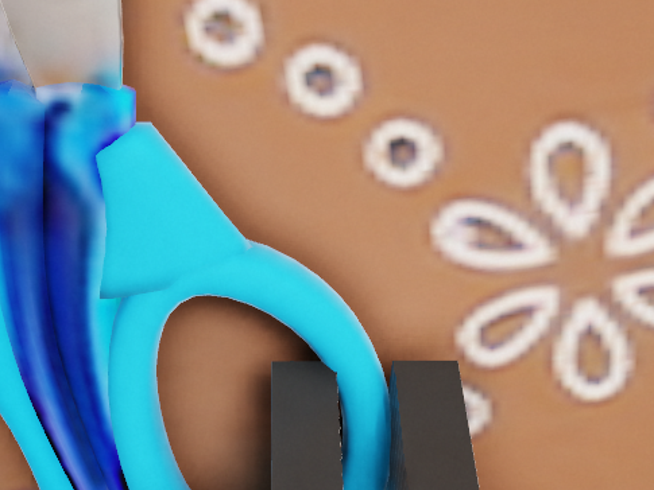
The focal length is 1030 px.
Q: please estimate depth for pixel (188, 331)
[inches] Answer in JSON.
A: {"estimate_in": 5.2}
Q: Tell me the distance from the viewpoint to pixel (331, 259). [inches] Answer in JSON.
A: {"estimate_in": 5.1}
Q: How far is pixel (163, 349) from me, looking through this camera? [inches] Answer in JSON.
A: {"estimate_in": 5.2}
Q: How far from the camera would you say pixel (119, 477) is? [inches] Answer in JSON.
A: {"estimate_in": 4.9}
